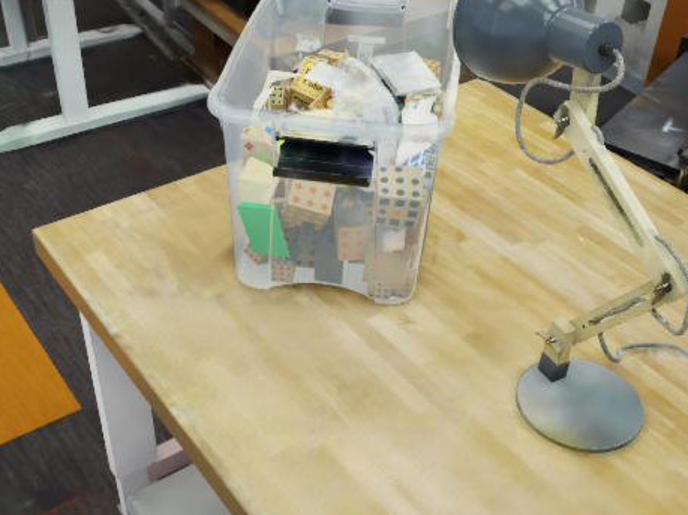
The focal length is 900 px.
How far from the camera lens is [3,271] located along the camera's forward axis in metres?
2.36

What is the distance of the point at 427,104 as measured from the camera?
1.25m

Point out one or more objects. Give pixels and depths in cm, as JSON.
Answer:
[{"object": "white rectangular packet", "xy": [412, 69], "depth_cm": 134.8}]

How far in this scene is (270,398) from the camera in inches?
42.12

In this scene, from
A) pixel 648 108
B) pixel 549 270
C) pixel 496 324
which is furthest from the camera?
pixel 648 108

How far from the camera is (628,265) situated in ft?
4.28

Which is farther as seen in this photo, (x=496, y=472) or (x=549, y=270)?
(x=549, y=270)

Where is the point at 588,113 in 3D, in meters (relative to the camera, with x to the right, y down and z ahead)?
(0.258, -0.153, 0.956)

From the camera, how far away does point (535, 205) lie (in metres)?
1.42

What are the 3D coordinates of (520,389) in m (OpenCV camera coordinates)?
(0.213, 0.160, 1.090)

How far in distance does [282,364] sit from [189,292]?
0.615ft

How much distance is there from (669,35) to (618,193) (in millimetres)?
2146

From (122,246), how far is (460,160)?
58.2 cm

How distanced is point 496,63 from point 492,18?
0.166 feet

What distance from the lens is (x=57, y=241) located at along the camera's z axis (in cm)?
129.1

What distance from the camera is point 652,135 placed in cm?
159.4

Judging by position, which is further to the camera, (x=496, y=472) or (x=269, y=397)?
(x=269, y=397)

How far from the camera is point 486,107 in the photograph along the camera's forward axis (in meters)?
1.66
